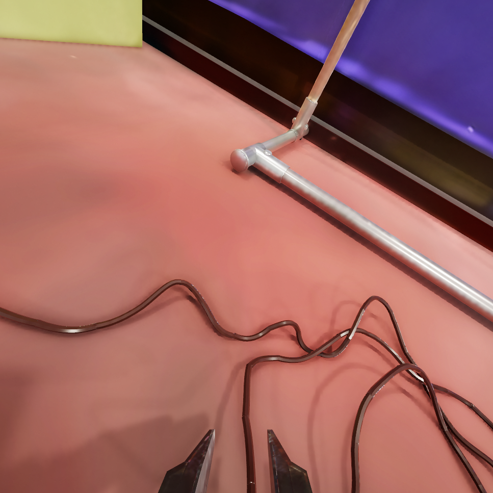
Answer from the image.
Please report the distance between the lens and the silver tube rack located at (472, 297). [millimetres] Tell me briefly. The depth is 308 millimetres.
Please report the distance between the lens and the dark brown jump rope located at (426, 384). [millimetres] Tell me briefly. The depth is 195 millimetres.
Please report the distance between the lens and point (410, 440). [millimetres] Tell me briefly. The depth is 187 millimetres.
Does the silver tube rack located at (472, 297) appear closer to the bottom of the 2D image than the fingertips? No.
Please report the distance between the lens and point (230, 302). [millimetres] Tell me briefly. The depth is 211 millimetres.
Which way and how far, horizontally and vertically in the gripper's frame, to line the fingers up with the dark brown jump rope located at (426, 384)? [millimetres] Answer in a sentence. Move the gripper 154 millimetres to the right and 13 millimetres down.
